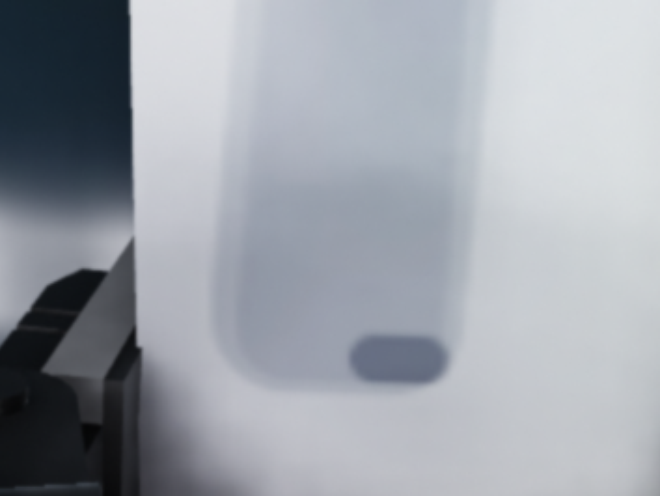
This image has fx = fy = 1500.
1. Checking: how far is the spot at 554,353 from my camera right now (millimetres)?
Around 122 millimetres.
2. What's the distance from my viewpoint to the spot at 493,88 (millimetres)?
The depth is 117 millimetres.
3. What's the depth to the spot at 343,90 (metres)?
About 0.119 metres from the camera.
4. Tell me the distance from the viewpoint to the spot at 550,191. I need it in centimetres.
Depth: 11.9 centimetres.
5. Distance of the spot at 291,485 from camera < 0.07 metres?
no
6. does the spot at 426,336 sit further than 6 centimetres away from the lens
yes
